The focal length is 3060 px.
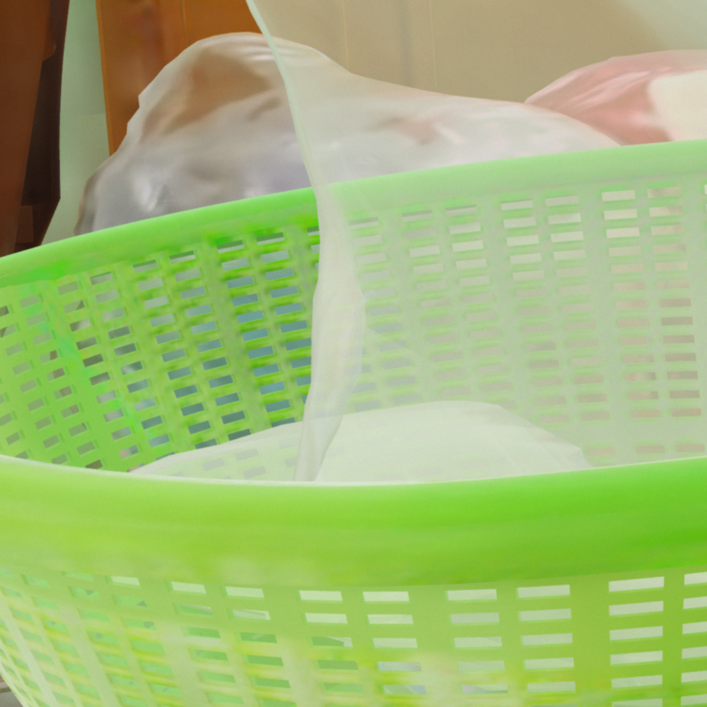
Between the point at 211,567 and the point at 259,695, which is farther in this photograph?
the point at 259,695

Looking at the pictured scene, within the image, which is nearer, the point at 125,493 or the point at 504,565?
the point at 504,565

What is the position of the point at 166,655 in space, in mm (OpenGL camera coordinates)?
(-27, -44, -445)

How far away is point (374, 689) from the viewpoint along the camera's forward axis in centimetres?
42.7

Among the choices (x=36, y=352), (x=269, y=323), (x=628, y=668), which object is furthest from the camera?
(x=269, y=323)

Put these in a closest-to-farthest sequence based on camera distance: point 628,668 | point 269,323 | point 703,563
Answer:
1. point 703,563
2. point 628,668
3. point 269,323

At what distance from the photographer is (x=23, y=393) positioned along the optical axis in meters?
0.604

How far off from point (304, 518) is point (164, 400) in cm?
24.0

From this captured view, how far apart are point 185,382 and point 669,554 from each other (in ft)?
0.879

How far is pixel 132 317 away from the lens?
2.086 ft

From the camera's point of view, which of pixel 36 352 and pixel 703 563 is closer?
pixel 703 563

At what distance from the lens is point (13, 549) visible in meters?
0.424

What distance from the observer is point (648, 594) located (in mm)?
407

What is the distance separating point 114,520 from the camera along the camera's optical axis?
16.26 inches

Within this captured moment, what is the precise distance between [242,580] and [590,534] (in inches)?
1.88

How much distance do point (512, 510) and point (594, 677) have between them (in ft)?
0.121

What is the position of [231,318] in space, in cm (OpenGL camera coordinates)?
(-2.6, 0.8, -65.2)

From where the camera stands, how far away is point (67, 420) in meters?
0.613

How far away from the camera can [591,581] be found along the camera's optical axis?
1.336 ft

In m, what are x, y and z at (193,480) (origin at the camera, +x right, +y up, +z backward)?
(-0.022, -0.017, -0.420)

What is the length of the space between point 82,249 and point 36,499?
0.689 ft

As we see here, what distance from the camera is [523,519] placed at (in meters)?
0.388

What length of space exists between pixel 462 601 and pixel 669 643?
0.028 m
